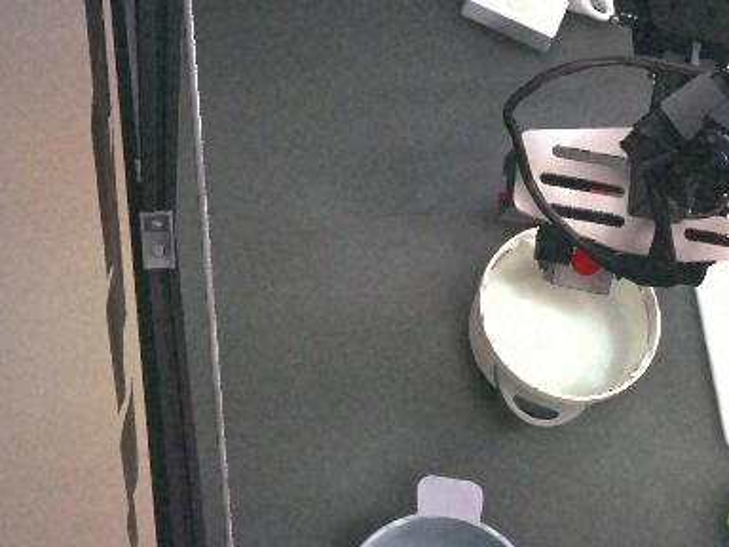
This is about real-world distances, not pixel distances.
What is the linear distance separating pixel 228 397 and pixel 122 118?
0.685 feet

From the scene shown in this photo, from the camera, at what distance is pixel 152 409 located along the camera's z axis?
2.371 feet

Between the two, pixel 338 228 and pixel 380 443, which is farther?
pixel 338 228

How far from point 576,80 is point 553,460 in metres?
0.29

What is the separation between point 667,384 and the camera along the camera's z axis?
0.78 meters

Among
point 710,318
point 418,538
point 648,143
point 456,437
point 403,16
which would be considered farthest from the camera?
point 403,16

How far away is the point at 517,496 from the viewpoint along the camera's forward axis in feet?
2.42

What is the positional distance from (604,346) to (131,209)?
0.33 m

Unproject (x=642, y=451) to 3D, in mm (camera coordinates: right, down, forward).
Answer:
(180, 115, 763)

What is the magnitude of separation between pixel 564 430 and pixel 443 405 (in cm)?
8.1

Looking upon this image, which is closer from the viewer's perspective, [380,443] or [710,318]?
[380,443]

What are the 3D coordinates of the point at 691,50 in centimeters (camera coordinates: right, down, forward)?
(16.2, -11.0, 58.1)

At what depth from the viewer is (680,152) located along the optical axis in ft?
1.64

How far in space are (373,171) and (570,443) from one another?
0.23 meters

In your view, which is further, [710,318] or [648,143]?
[710,318]

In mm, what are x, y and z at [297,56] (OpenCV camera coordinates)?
(-48, -154, 833)

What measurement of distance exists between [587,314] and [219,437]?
500 mm

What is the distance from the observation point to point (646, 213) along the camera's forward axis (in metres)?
0.59

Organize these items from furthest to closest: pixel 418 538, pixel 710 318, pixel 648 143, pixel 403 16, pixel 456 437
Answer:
pixel 403 16
pixel 710 318
pixel 456 437
pixel 418 538
pixel 648 143

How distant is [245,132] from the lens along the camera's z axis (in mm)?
804

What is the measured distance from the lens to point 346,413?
0.74 meters

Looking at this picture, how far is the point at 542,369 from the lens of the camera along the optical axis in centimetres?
76.9

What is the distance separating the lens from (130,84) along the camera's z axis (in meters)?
0.81
